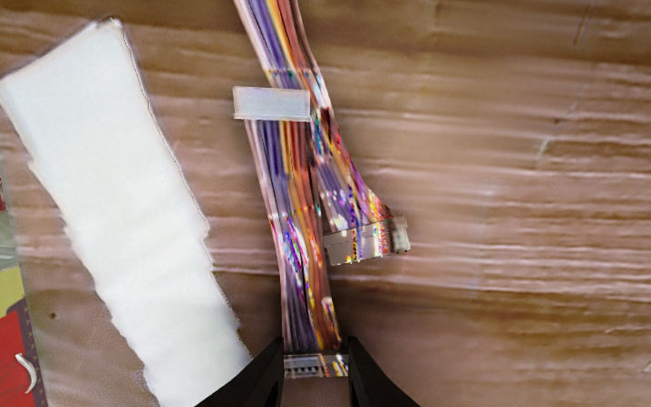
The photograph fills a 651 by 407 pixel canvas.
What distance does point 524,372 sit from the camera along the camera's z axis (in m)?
0.101

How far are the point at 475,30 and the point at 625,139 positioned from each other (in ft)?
0.211

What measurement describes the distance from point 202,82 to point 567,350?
17.4 centimetres

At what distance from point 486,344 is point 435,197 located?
0.221 feet

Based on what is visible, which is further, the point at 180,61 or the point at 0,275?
the point at 0,275

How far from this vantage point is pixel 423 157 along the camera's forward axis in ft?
0.275

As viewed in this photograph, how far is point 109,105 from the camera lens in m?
0.081

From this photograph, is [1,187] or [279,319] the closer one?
[279,319]

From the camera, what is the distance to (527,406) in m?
0.104

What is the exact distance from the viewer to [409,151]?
0.083 m

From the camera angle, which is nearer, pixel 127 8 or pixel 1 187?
pixel 127 8

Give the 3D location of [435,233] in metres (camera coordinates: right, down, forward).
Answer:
(0.041, 0.011, 0.089)

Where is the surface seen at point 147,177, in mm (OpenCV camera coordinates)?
(-63, -9, 86)

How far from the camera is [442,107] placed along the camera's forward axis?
0.264ft

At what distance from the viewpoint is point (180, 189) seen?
8.7cm

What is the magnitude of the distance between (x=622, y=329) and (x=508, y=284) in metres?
0.053

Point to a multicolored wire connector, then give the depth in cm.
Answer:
[292, 138], 7.7 cm

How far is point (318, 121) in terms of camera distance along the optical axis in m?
0.079
